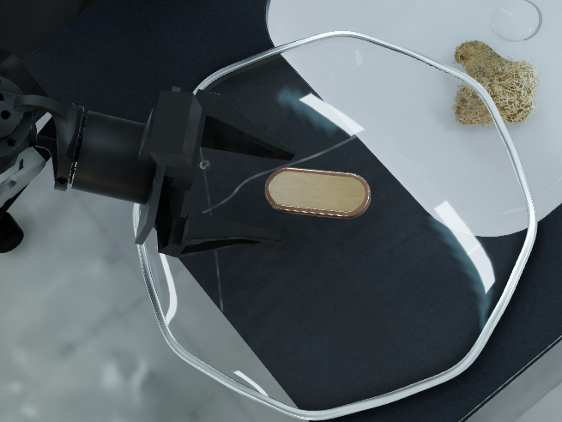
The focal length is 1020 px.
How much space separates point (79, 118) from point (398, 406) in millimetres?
314

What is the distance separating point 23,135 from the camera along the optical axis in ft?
2.269

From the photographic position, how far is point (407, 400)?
0.759 m

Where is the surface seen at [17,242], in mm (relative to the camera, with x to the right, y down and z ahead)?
(-436, 52, 1682)

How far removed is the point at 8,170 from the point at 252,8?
0.289 m

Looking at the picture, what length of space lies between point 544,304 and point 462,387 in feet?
0.287

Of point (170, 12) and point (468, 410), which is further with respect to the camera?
point (170, 12)

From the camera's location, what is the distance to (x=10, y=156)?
2.276 feet

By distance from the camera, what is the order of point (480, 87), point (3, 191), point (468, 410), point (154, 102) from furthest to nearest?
point (154, 102) → point (480, 87) → point (468, 410) → point (3, 191)

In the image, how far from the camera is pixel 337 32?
84.4 cm

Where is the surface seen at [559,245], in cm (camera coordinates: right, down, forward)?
(21.1, 2.6, 77.5)

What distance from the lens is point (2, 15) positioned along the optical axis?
1.010m

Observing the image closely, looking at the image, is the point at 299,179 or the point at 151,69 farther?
the point at 151,69

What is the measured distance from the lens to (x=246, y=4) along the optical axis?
88.3cm

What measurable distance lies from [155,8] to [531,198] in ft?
1.194

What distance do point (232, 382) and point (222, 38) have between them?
29.7 cm

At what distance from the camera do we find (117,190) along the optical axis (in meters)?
0.717

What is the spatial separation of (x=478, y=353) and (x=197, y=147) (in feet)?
0.832

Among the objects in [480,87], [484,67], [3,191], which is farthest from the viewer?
[484,67]

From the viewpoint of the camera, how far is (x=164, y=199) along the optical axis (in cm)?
75.2

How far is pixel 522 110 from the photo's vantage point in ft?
3.123

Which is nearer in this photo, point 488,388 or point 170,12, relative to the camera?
point 488,388

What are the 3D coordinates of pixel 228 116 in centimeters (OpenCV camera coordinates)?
(-3.7, -6.8, 73.2)
